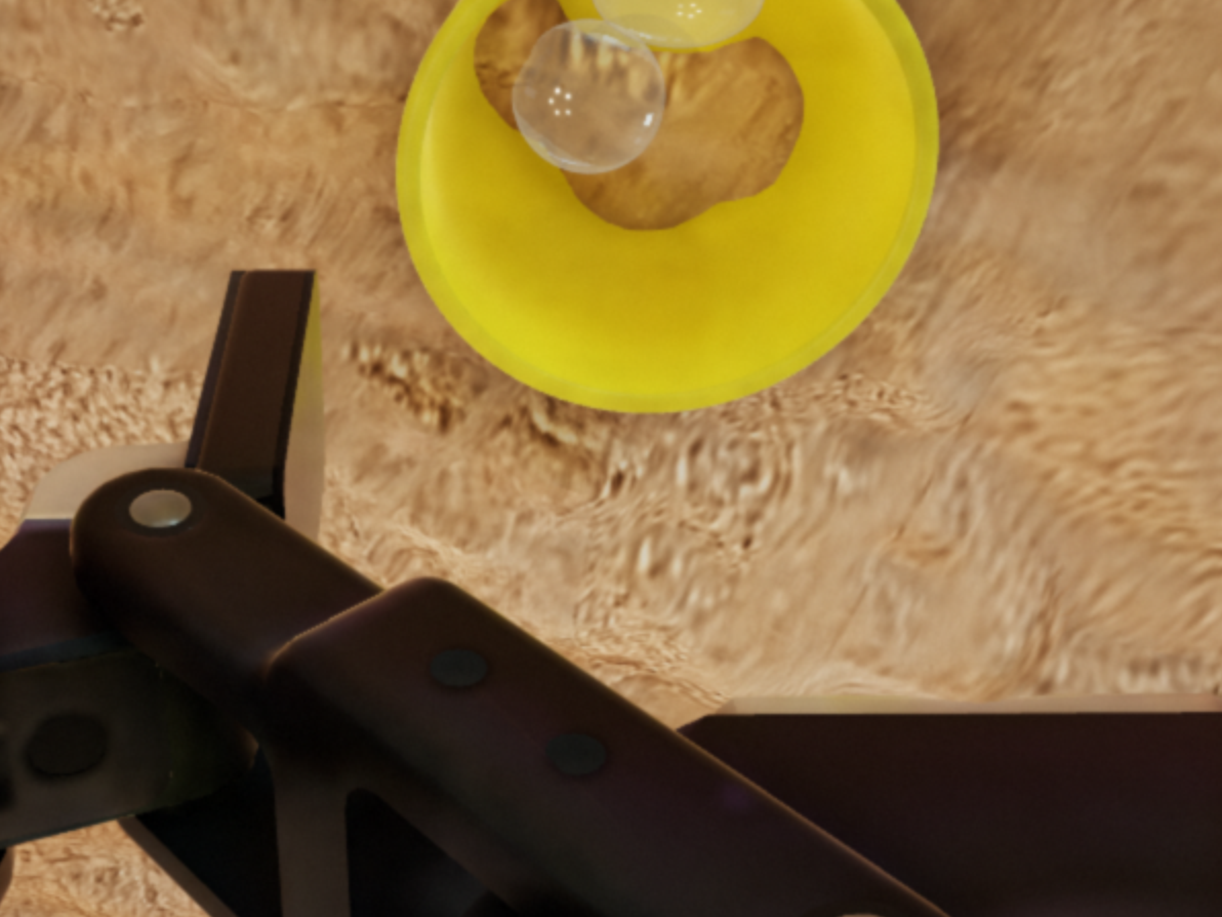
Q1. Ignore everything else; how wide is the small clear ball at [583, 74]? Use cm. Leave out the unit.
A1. 1.9

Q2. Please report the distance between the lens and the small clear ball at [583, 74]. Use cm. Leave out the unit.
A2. 21.0

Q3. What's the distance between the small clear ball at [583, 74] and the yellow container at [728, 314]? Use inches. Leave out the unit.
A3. 1.4

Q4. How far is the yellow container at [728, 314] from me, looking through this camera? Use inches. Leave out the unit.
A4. 8.5

